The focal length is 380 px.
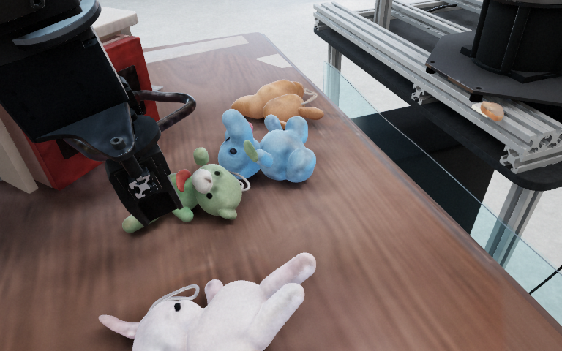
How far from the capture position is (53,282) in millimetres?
227

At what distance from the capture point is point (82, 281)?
8.95 inches

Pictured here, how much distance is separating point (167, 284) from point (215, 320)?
0.065 metres

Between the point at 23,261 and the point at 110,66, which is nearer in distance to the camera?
the point at 110,66

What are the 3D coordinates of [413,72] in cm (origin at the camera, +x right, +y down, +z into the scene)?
(14.7, -11.6, 42.8)

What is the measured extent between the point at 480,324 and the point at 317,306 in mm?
83

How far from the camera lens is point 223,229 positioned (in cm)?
25.7

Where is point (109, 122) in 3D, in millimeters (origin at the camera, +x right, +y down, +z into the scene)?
(-77, -24, 173)

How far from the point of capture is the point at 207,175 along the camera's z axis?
246mm

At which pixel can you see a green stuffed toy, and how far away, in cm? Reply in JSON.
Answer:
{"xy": [203, 191], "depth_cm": 24.5}

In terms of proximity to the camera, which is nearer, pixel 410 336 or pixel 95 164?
pixel 410 336

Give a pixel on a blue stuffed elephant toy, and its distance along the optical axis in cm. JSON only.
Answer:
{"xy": [290, 149], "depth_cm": 28.1}

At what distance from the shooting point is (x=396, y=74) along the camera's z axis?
489 mm

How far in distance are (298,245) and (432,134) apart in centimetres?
53.3

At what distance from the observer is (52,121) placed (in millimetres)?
171

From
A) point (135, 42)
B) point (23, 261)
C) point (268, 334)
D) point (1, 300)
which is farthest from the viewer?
point (135, 42)

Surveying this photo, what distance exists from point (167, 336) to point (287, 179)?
14.9 centimetres

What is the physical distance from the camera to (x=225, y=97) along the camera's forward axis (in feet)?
1.351

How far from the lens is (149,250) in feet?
0.802

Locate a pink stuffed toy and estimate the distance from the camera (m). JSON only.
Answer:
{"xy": [237, 310], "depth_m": 0.171}
